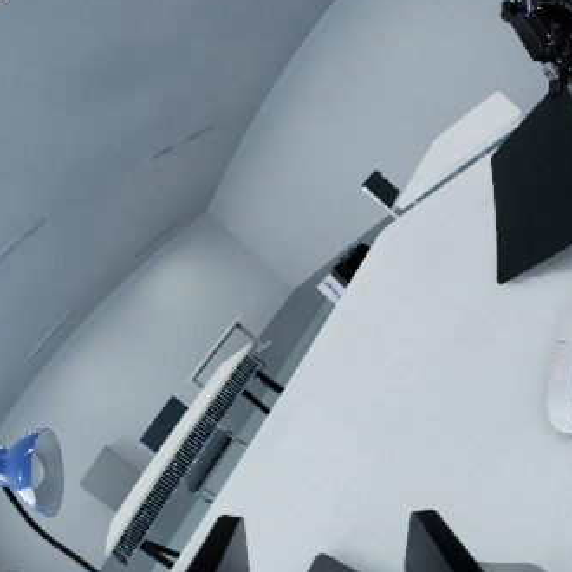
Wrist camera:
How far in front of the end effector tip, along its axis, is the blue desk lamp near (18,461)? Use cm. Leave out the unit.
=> 15.5
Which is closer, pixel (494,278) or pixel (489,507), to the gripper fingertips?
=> pixel (489,507)
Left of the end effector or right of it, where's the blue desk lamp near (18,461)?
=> left
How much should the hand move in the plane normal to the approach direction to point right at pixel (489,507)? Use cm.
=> 10.2 to the right; 4.6 down
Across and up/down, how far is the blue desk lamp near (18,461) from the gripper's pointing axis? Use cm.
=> 34.0 to the left; 8.6 down
